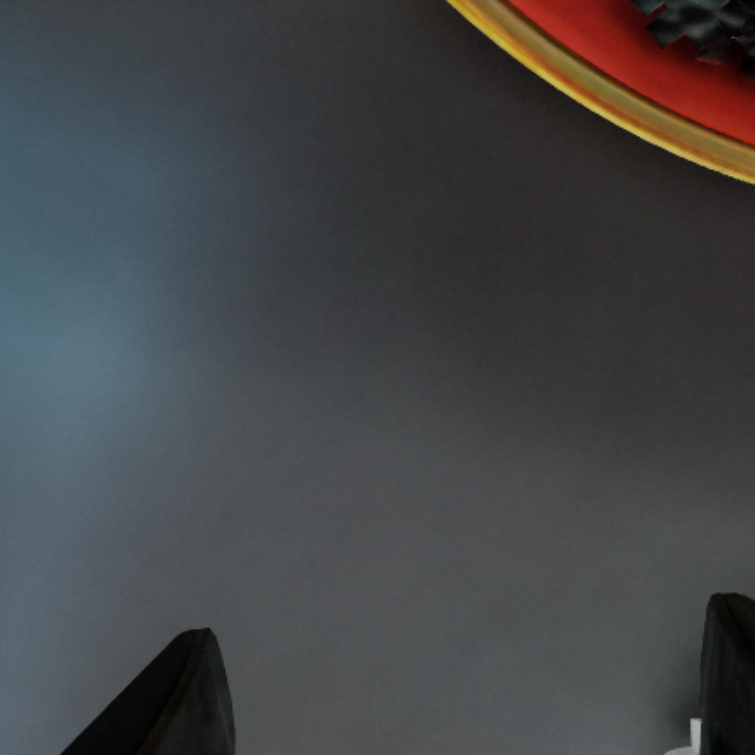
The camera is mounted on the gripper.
In my own camera frame, to point at the spot at pixel <62, 18> I have to go up.
The lateral move that lines the hand up with the spot at pixel <208, 572> is 4 centimeters left.
In the left-right direction, the spot at pixel <659, 637> is displaced from the claw by 4 centimeters right.
